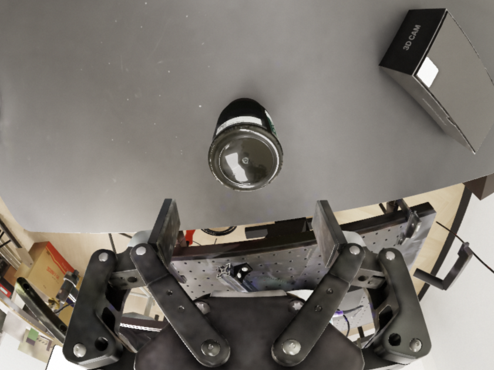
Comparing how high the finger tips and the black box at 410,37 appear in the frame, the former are lower.
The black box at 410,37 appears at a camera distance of 19.9 centimeters.
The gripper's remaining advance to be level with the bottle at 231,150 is 4.8 centimeters.
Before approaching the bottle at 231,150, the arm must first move 1.2 centimeters to the left and 1.3 centimeters up.
